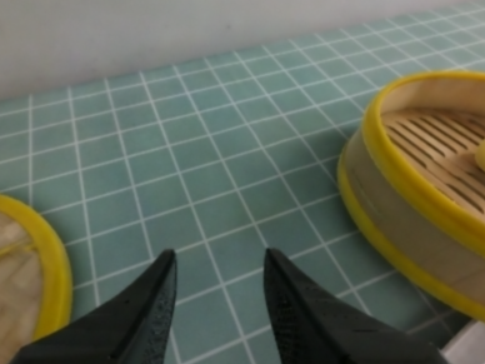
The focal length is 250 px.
How far ahead, along the approach direction, is the point at (x=71, y=31) from the gripper fingers? (Unit: inches)
9.2in ahead.
The point at (x=71, y=31) left of the gripper? Return a boolean.
true
Please estimate the fingertips' distance from the point at (x=389, y=103). (Unit: inches)
The gap is 9.9in.
